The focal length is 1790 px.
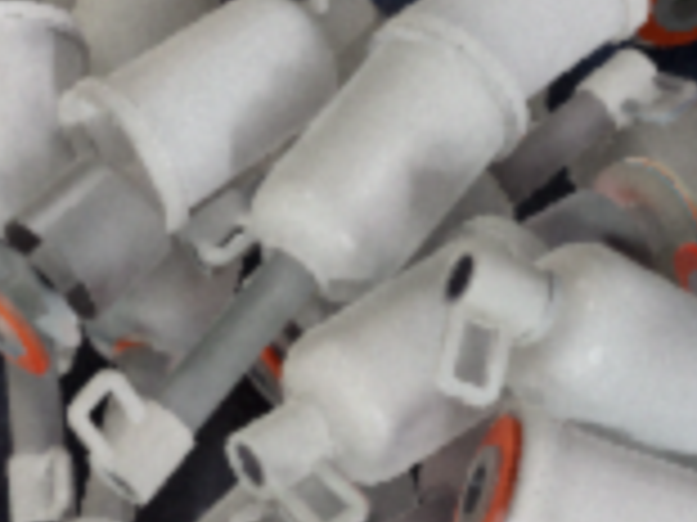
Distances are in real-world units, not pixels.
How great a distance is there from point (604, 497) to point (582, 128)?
251 millimetres

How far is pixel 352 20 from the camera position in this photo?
35.02 inches

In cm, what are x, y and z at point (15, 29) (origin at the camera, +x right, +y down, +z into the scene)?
(-16.3, -11.3, 87.7)

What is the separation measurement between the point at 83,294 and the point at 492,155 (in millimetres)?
205

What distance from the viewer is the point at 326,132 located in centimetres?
78.0

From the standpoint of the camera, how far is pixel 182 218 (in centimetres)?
83.5

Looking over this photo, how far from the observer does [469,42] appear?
2.594 feet

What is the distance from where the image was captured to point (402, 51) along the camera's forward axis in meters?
0.797

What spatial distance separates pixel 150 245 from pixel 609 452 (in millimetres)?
241

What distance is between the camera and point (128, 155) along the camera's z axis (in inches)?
34.74

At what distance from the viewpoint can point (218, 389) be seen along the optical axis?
2.454ft

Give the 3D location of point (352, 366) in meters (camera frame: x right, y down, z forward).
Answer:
(0.002, 0.043, 0.726)

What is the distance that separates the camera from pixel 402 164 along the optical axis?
0.771 metres

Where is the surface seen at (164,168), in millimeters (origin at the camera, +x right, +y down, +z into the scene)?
(-83, -42, 811)

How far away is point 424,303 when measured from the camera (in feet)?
2.461
